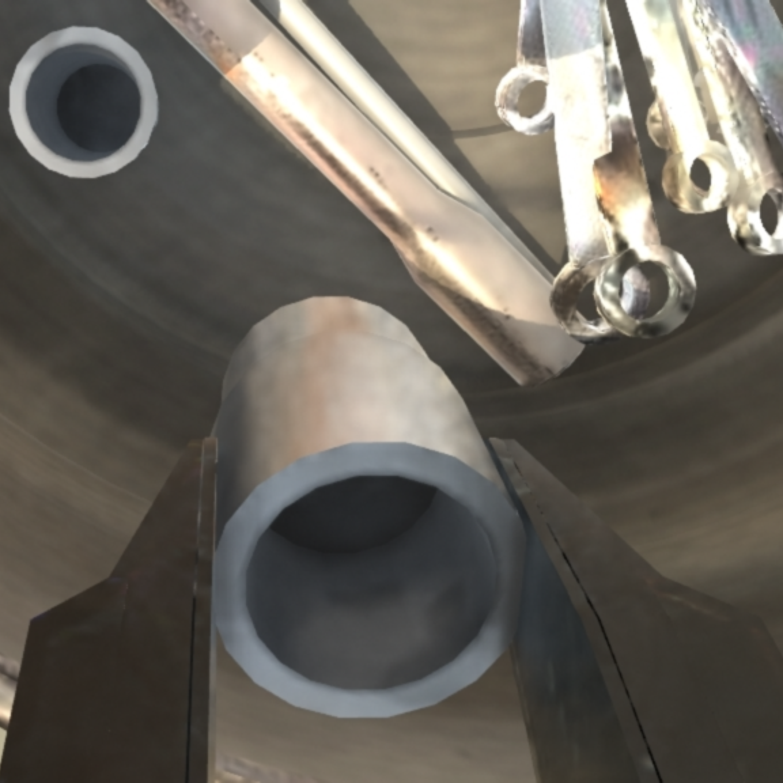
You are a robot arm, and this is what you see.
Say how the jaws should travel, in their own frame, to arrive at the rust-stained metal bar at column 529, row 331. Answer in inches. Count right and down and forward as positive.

(+2.4, +2.9, +6.3)

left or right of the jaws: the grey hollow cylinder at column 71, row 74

left

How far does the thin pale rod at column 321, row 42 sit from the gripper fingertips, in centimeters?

18.4

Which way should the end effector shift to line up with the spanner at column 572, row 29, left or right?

right

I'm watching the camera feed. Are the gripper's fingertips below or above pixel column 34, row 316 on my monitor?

below

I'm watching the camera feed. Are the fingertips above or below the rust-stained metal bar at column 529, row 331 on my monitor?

below

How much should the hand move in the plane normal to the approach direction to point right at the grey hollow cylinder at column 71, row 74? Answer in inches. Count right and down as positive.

(-1.9, +0.6)

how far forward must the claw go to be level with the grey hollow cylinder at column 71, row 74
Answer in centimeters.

17.6

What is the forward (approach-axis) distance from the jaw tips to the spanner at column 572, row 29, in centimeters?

16.4

